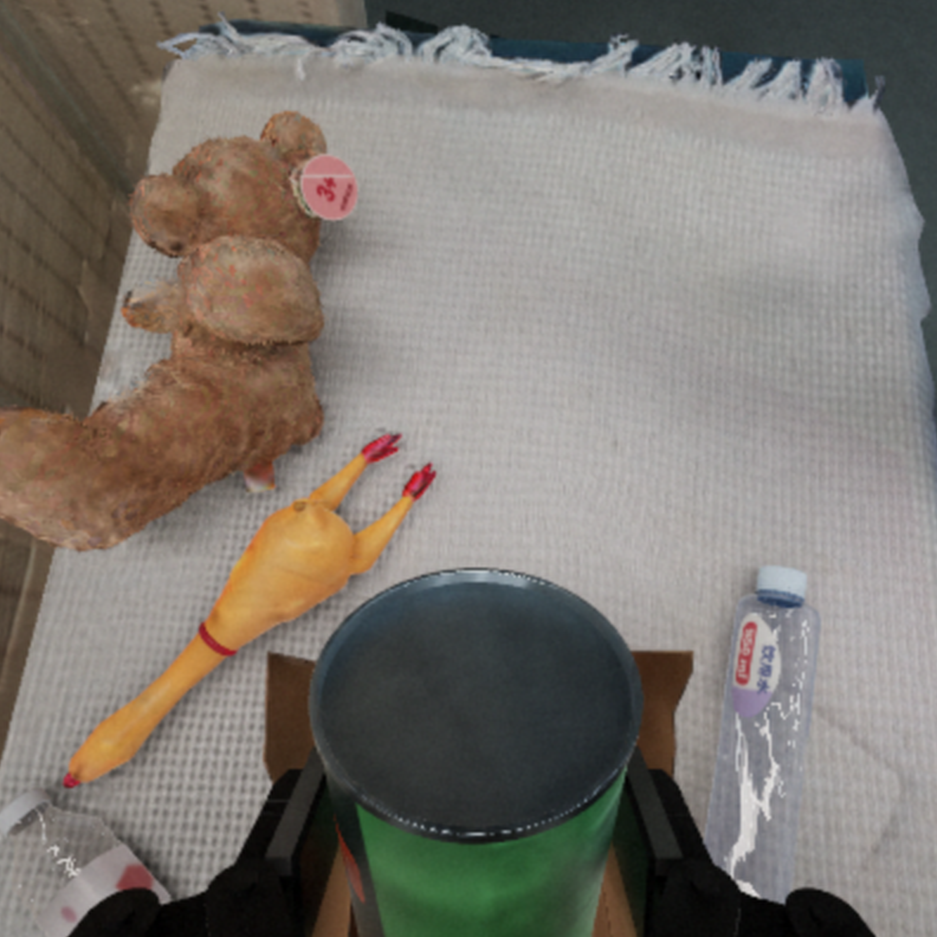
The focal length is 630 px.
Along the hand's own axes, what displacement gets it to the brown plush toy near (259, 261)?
left by 13.2 centimetres, up by 15.7 centimetres, forward by 25.4 centimetres
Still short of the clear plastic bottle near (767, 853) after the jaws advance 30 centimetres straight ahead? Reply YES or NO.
NO
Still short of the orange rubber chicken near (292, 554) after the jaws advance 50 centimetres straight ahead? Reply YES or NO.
NO
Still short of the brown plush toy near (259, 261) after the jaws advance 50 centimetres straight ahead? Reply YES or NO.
NO
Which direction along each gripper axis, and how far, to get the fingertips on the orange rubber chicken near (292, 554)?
left by 13.2 centimetres, down by 3.4 centimetres, forward by 28.1 centimetres
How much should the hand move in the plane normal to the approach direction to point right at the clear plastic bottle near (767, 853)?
right by 17.9 centimetres, down by 20.2 centimetres
